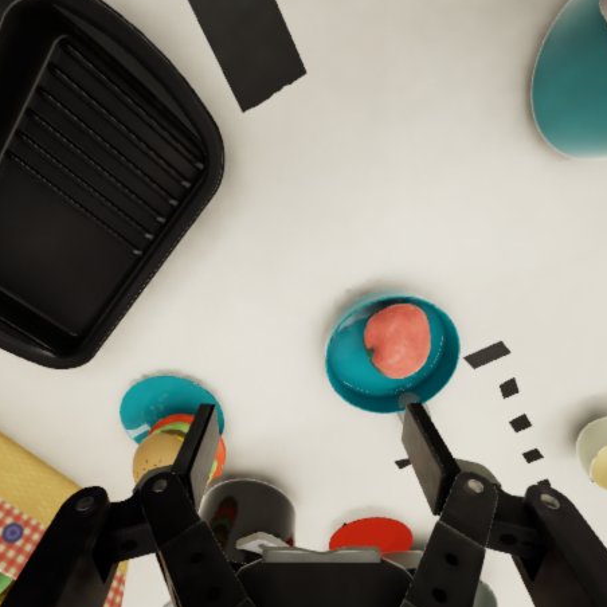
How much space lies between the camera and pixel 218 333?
281 mm

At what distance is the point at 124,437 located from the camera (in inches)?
12.56

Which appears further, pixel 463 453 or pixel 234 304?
pixel 463 453

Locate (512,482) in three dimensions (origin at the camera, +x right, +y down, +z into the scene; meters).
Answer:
(0.239, 0.208, 0.357)

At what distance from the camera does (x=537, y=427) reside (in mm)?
329

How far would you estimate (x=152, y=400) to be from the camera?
30.2 centimetres

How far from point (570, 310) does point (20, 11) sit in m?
0.448

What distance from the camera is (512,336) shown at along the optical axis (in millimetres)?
291

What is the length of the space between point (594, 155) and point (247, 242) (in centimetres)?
24.4

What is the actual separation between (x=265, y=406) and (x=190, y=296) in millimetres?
132

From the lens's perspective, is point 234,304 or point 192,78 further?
point 234,304

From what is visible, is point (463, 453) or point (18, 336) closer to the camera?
point (18, 336)

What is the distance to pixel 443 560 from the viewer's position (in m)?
0.072

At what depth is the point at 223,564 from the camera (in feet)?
0.230

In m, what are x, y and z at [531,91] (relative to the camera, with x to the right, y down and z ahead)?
(0.153, -0.141, 0.220)

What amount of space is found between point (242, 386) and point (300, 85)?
0.251m

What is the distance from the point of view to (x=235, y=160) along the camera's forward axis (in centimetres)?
23.4
